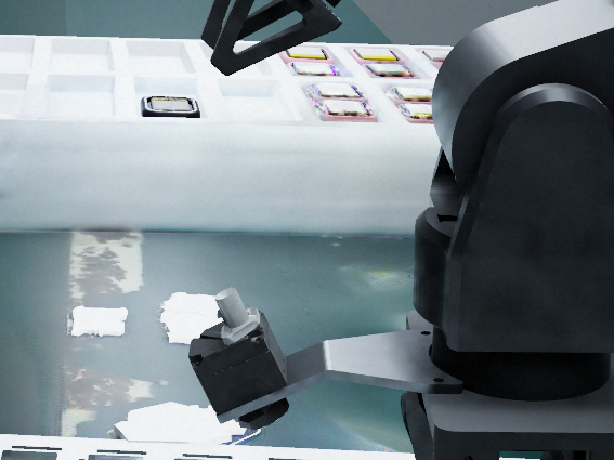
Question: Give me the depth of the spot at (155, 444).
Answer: roughly 78.9 centimetres

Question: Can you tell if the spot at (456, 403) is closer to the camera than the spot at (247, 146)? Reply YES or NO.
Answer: YES

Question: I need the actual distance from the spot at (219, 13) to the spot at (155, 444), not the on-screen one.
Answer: roughly 38.7 centimetres

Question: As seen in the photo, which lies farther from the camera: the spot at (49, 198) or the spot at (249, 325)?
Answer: the spot at (49, 198)

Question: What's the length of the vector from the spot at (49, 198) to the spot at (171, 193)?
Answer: roughly 7.9 centimetres

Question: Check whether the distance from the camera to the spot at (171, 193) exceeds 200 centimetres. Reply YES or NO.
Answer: NO

